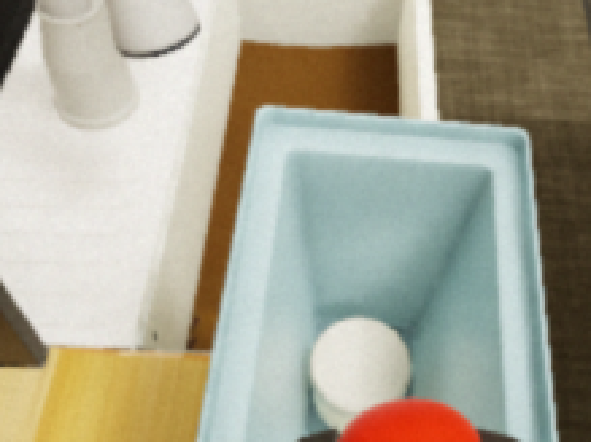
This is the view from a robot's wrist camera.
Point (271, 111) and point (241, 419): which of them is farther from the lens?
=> Point (271, 111)
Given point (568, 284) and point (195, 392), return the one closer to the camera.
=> Point (195, 392)
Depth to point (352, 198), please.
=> 0.324 meters
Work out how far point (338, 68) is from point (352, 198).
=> 0.374 meters
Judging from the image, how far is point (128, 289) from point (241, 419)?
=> 0.189 meters
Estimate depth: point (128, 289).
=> 0.418 meters
